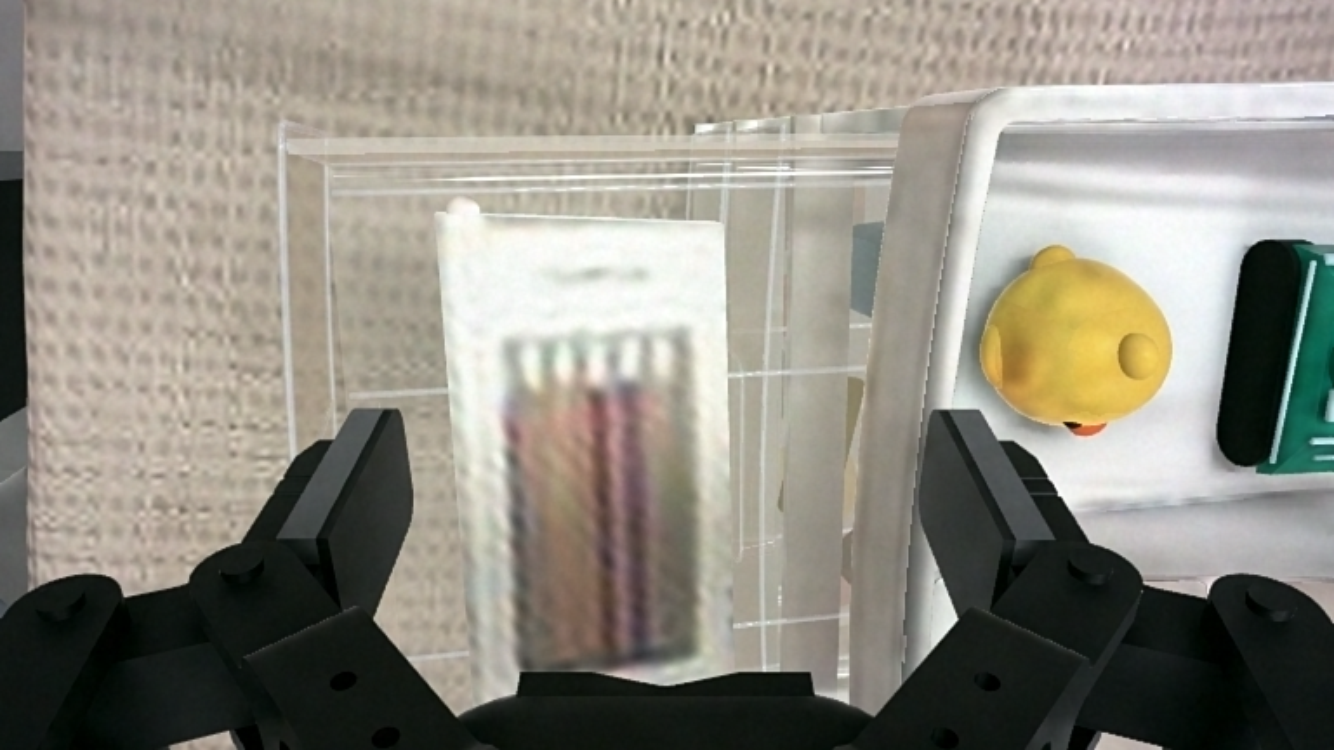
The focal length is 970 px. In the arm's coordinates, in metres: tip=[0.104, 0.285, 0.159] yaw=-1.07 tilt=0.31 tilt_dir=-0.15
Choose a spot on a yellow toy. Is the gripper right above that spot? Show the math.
Yellow toy: at (1095, 315)
Going straight down, the gripper lands at: (606, 346)
Gap right in the picture ≈ 0.080 m
Gap up in the picture ≈ 0.019 m
Picture right, in the arm's axes = (cos(yaw), sin(yaw)) = (cos(-1.07), sin(-1.07)) = (0.480, -0.877)
Picture up, in the arm's axes = (-sin(yaw), cos(yaw)) = (0.877, 0.480)
Move = gap right × picture right + gap up × picture up = 0.080 × (0.480, -0.877) + 0.019 × (0.877, 0.480) = (0.055, -0.061) m
Target = tip + move = (0.104, 0.285) + (0.055, -0.061) = (0.159, 0.224) m
Length of the move = √(0.055² + (-0.061)²) = 0.082 m
Lined up (within 0.02 m)? 0.082 ≥ 0.02, so no
